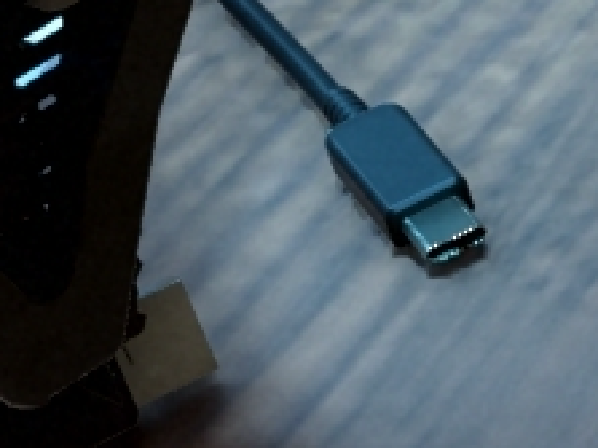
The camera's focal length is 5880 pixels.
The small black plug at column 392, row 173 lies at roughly 72 centimeters from the camera.
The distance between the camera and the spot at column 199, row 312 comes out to 71 centimeters.
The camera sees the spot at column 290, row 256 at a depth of 72 centimeters.
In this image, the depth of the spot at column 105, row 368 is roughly 69 centimeters.
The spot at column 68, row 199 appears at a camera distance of 66 centimeters.
